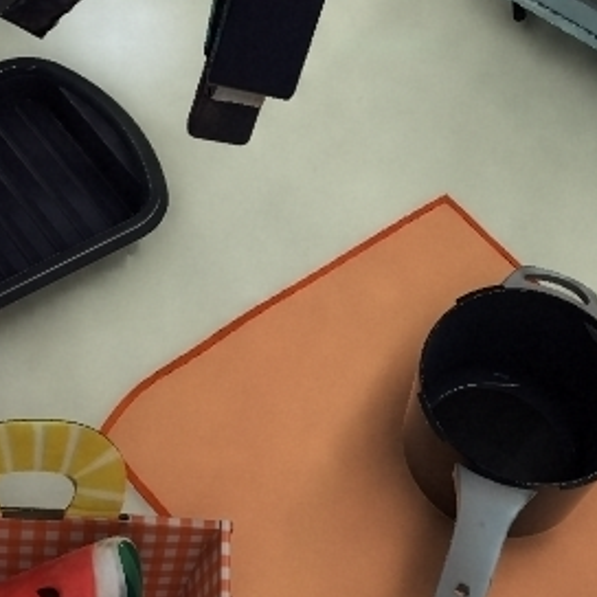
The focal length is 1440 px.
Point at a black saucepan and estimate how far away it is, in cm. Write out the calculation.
Position in the image: (527, 398)
Edges: (419, 365), (575, 509)
Size in the image = √((575 − 419)² + (509 − 365)²) = 212 px
True size ≈ 11.1 cm
Depth = focal length × true size ÷ size in the image = 1440 × 11.1 ÷ 212 = 75.4 cm
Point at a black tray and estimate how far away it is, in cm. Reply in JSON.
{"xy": [49, 150], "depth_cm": 87.4}
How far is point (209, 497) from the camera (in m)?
0.76
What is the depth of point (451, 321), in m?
0.76
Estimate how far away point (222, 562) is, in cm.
62.9
